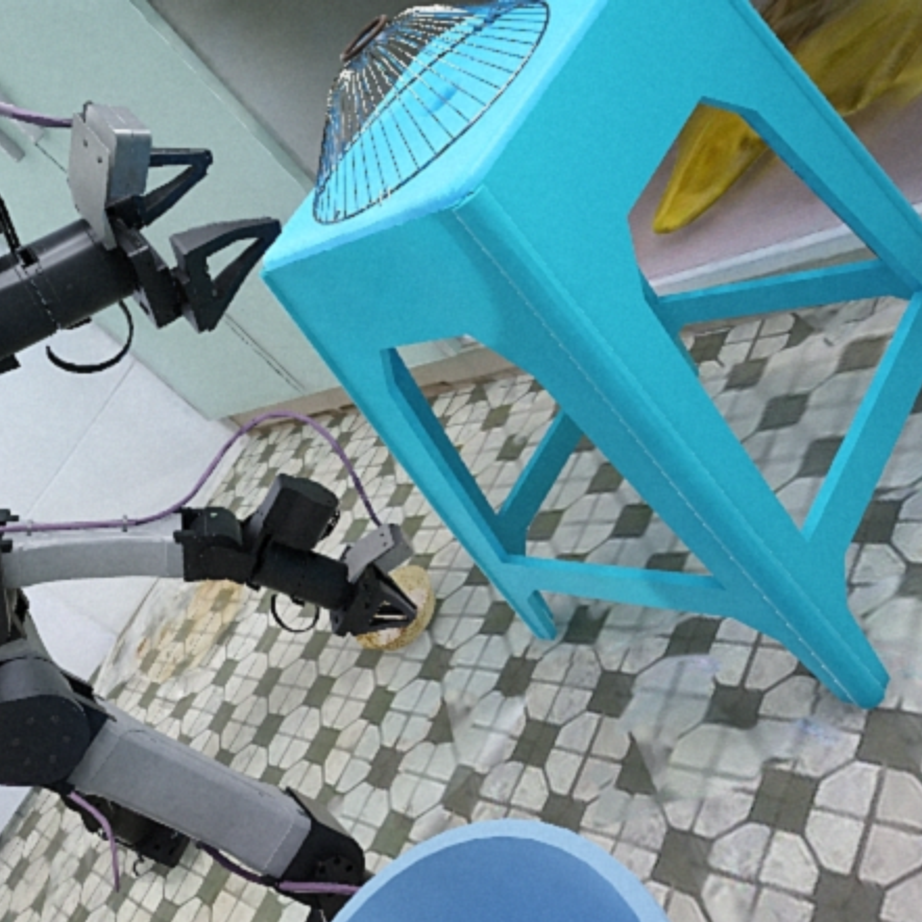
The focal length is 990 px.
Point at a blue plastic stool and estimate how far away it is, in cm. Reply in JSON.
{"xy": [553, 224], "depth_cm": 57.0}
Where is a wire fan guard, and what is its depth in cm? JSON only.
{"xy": [364, 44], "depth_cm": 63.8}
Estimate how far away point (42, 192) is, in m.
1.478
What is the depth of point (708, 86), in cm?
63.5
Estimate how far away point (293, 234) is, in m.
0.725
